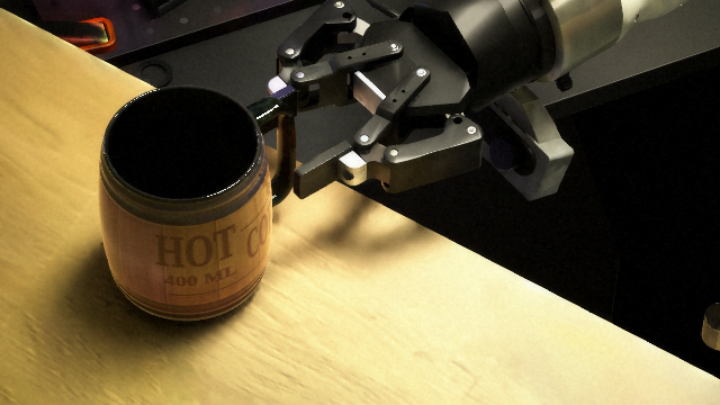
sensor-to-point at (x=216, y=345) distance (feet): 4.9
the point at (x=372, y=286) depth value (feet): 5.0
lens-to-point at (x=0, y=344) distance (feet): 4.9
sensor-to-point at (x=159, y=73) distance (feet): 6.1
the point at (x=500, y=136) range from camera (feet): 5.3
